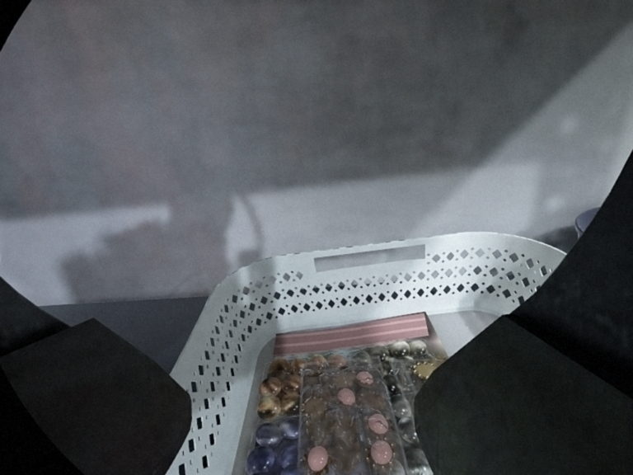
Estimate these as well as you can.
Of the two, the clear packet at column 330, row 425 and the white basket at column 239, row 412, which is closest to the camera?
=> Should be the clear packet.
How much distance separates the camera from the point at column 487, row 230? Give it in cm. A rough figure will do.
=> It's about 31 centimeters away.
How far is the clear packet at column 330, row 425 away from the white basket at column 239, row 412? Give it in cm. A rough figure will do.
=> 7 centimeters or so.
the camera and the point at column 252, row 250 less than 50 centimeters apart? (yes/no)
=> Yes
